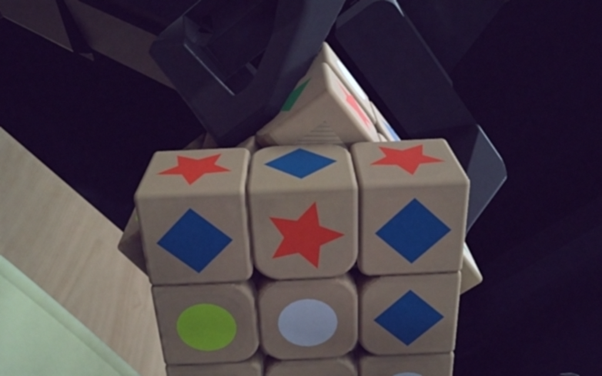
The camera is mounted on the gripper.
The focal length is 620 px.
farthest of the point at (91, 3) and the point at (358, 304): point at (91, 3)
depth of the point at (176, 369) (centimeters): 12.0
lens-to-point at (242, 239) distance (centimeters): 10.7
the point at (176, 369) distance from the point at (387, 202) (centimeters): 5.3
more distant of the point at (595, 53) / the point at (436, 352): point at (595, 53)
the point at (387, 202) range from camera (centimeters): 10.4
